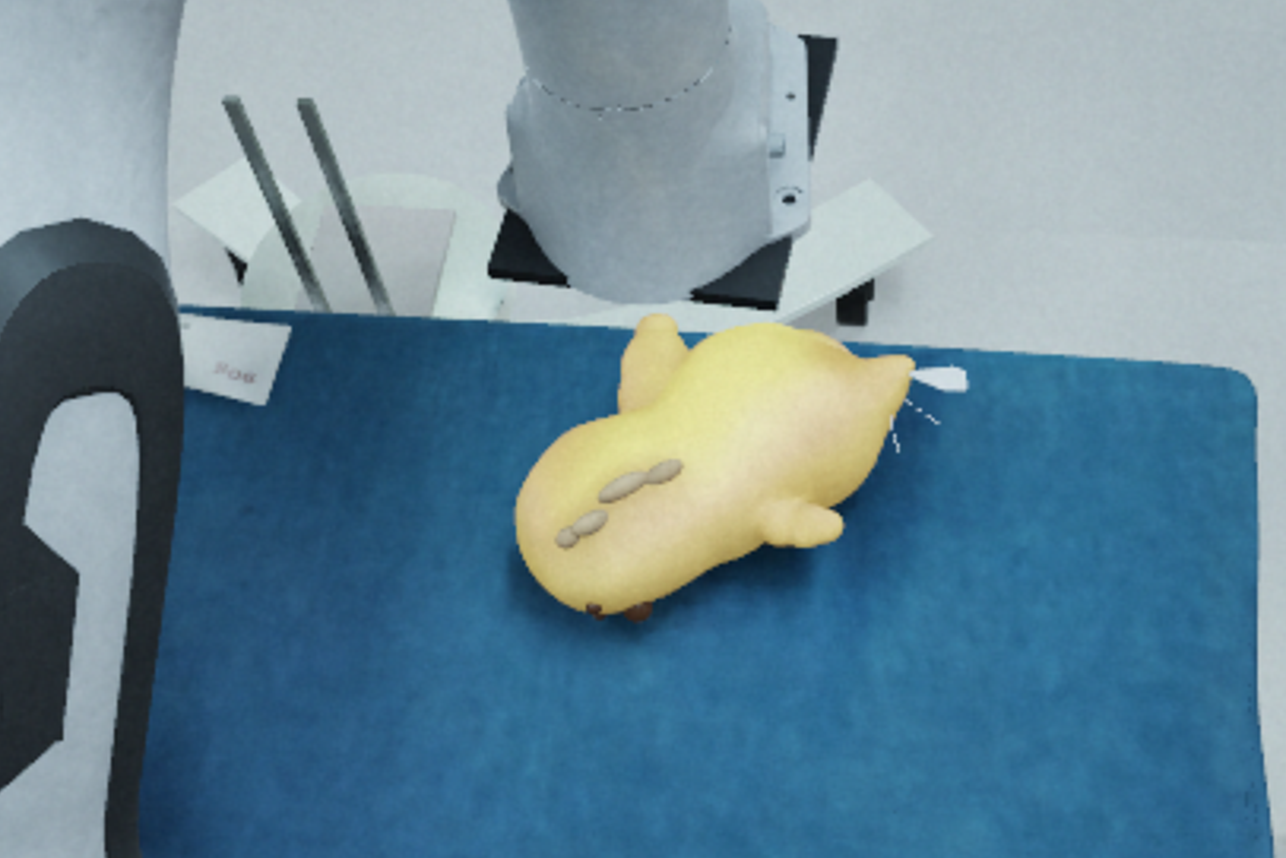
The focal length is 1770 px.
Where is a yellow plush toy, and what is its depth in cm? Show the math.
Pixel: (650, 485)
Edges: (585, 610), (821, 332)
Apparent span = sqrt((821 - 585)^2 + (610 - 332)^2) = 365 px
Actual span: about 18.1 cm
Distance from the camera = focal length * actual span / apparent span = 1770 * 18.1 / 365 = 87.8 cm
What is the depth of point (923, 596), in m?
0.898
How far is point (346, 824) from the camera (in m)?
0.870
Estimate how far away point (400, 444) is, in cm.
97.7
